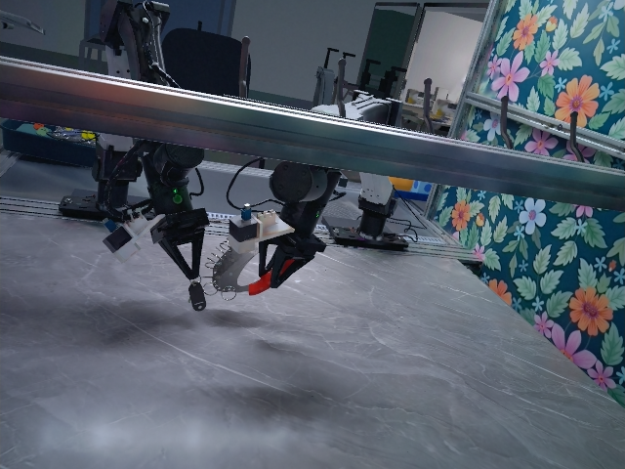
Euclidean distance the black key tag at (196, 292) to the spot at pixel (354, 386) - 284 millimeters
farther from camera (the black key tag at (196, 292) vs the spot at pixel (142, 238)) - the spot at pixel (142, 238)
range to the spot at pixel (354, 386) - 744 millimeters
distance from the spot at pixel (519, 429) to the spot at pixel (142, 238) - 765 millimeters
camera range to the spot at pixel (383, 246) - 1285 millimeters
measured depth of the spot at pixel (519, 429) - 735 millimeters
distant one of the spot at pixel (252, 442), the spot at pixel (572, 0) - the spot at pixel (572, 0)
line length the spot at pixel (383, 246) to the spot at pixel (572, 0) - 709 millimeters
